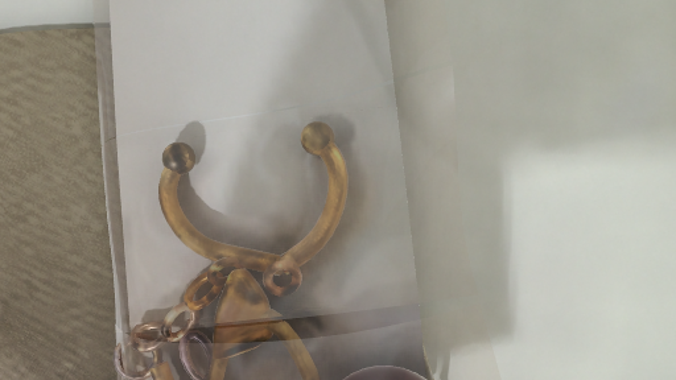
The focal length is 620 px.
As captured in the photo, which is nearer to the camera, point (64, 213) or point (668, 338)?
point (64, 213)

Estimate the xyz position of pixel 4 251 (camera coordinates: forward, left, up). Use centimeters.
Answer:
(13.2, 7.1, -1.3)

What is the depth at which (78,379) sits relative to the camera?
0.136m

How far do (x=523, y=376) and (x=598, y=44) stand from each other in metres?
0.081

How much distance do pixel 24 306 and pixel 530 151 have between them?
0.387 feet

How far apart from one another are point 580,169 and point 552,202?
0.010 metres

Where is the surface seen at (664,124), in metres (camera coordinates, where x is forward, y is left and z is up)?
(0.149, -0.078, 0.016)

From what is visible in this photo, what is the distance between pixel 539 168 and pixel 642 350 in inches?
2.08

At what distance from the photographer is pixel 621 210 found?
14.9 cm

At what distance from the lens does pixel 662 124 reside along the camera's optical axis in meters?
0.149

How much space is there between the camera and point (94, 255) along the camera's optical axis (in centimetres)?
13.4

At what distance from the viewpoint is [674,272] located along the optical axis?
0.500 ft

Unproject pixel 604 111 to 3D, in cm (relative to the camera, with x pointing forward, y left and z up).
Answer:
(14.7, -6.3, 1.9)

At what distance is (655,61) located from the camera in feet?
0.484

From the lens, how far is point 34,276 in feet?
0.436

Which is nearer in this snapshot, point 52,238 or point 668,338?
point 52,238

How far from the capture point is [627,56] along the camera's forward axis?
0.481 feet

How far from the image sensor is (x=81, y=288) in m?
0.134

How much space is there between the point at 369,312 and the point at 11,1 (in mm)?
100

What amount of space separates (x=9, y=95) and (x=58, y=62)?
0.012 metres
